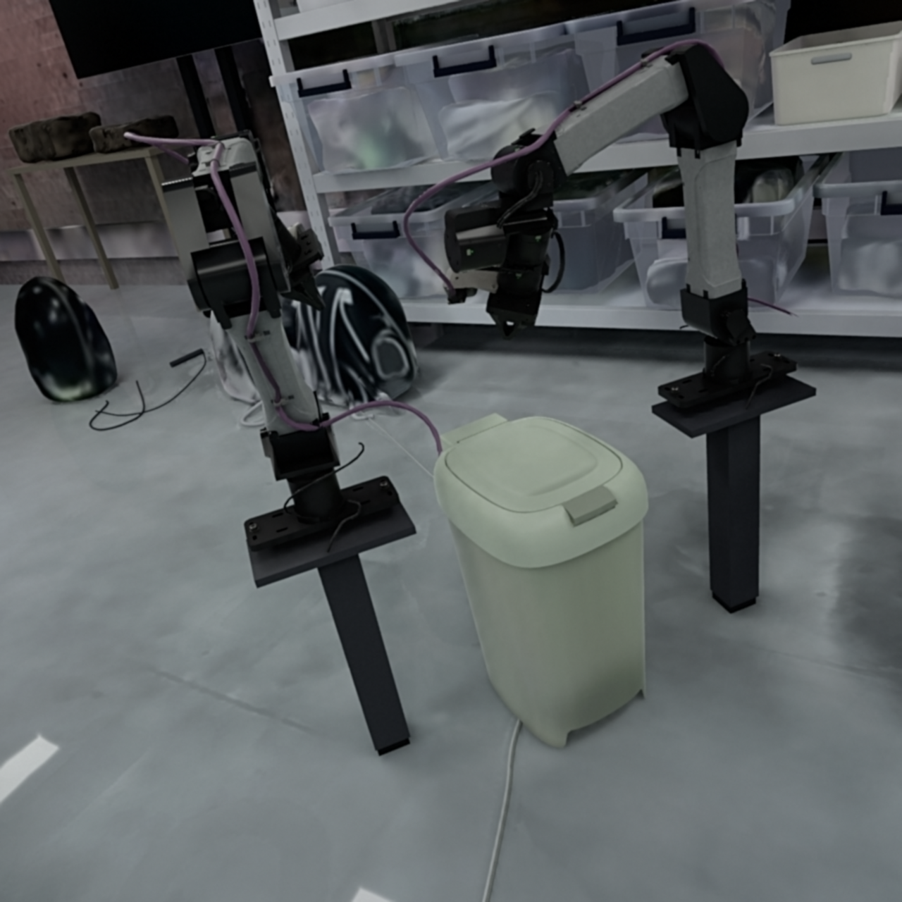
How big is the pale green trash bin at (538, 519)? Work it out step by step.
True size ≈ 43.9 cm
Opposite edges: (520, 419), (606, 715)
Apparent size = √((606 − 520)² + (715 − 419)²) = 308 px
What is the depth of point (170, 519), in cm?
193.9
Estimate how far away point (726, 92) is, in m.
0.93
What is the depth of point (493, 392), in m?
2.26
